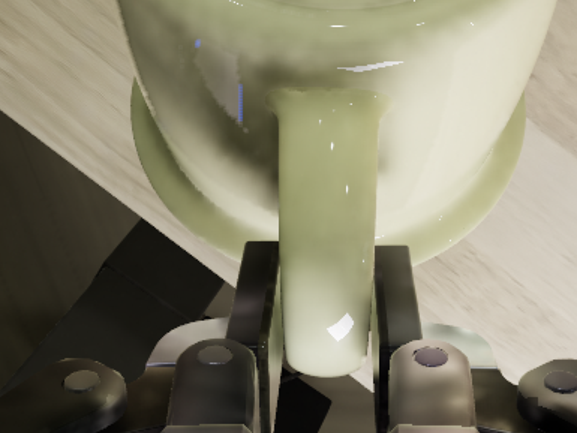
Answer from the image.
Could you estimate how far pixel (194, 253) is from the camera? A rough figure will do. 39 cm.
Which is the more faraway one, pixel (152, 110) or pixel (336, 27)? Pixel (152, 110).
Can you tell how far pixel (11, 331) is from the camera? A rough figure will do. 163 cm.
